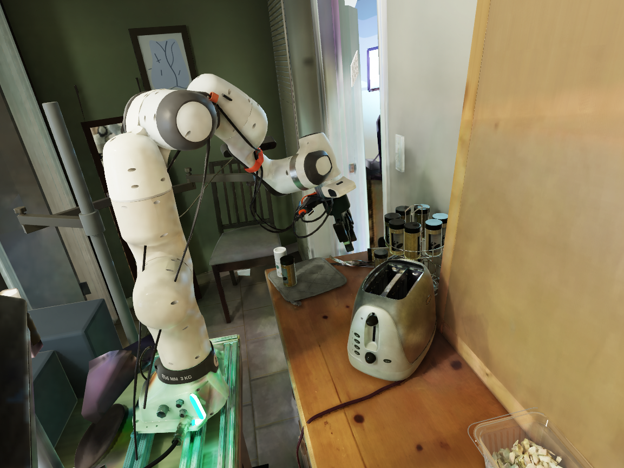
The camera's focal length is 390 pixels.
Operator: Between the spot at pixel 158,241 and the grey cloth near 316,280, which is further from where the shot was taken? Reply in plain English.
Robot: Between the spot at pixel 158,241 and the grey cloth near 316,280, the one that lies farther from the camera is the grey cloth near 316,280.
Operator: Which one is farther, camera-wise: the spot at pixel 454,450 or the chair near 247,244? Reply in plain English.
Robot: Checking the spot at pixel 454,450 against the chair near 247,244, the farther from the camera turns out to be the chair near 247,244.
Operator: More than 200 centimetres between the camera and the spot at pixel 468,199?
Robot: No
Operator: How far away does the silver toaster near 395,304 sit from the point where this was shot? Reply in plain English.
Robot: Relative to the camera, the silver toaster near 395,304 sits at a depth of 80.7 centimetres.
Operator: Checking: how far is the silver toaster near 395,304 from the power cord near 327,411? Reply in plain English.
Robot: The vector from the silver toaster near 395,304 to the power cord near 327,411 has a length of 25.3 centimetres.
Operator: In this picture, how far from the camera is the power cord near 327,411? Reply in plain English.
Robot: From where the picture was taken, the power cord near 327,411 is about 78.8 centimetres away.
